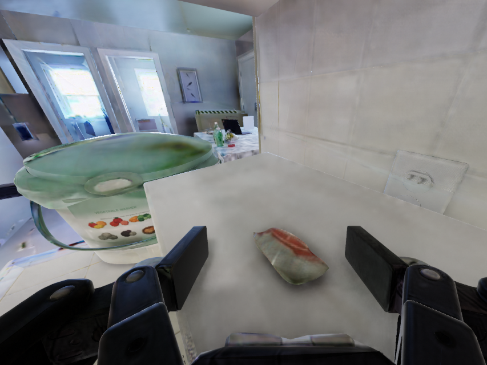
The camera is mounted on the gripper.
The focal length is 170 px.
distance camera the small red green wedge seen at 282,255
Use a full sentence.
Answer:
From the viewpoint of this photo, the small red green wedge seen at 282,255 is 0.112 metres away.
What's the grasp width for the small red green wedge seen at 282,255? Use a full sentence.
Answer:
Side to side, the width of the small red green wedge seen at 282,255 is about 0.026 metres.
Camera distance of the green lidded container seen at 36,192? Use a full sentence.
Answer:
In camera coordinates, the green lidded container seen at 36,192 has a depth of 0.259 metres.
